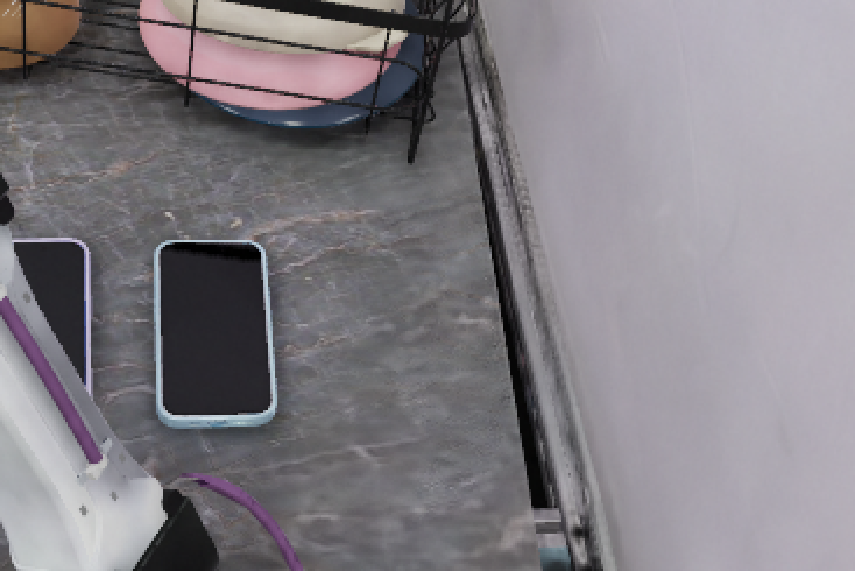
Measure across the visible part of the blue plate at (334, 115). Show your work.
Physical size ≈ 10.7 cm
Opposite edges: (214, 106), (360, 120)
Size in pixels = √((360 − 214)² + (120 − 106)²) = 147 px
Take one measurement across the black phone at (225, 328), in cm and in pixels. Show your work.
Physical size ≈ 6.9 cm
Opposite edges: (161, 330), (267, 327)
Size in pixels = √((267 − 161)² + (330 − 327)²) = 106 px
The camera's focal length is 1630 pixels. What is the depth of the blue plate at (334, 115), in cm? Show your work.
Depth = focal length × physical size ÷ size in pixels = 1630 × 10.7 ÷ 147 = 118.6 cm
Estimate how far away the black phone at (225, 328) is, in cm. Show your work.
Depth = focal length × physical size ÷ size in pixels = 1630 × 6.9 ÷ 106 = 106.1 cm
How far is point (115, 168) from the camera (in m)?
1.175
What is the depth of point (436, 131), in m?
1.274
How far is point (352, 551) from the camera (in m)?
1.004
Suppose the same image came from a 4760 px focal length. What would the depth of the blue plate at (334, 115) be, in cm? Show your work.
Depth = focal length × physical size ÷ size in pixels = 4760 × 10.7 ÷ 147 = 346.5 cm
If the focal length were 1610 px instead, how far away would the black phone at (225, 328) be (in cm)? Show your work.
Depth = focal length × physical size ÷ size in pixels = 1610 × 6.9 ÷ 106 = 104.8 cm
